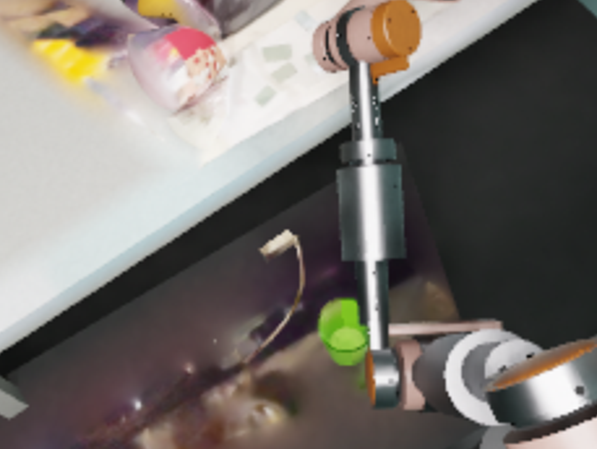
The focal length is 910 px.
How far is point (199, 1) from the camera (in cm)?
119.0
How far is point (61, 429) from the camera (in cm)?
157.0
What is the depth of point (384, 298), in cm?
87.0
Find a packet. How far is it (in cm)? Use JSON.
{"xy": [170, 77], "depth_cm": 114.1}
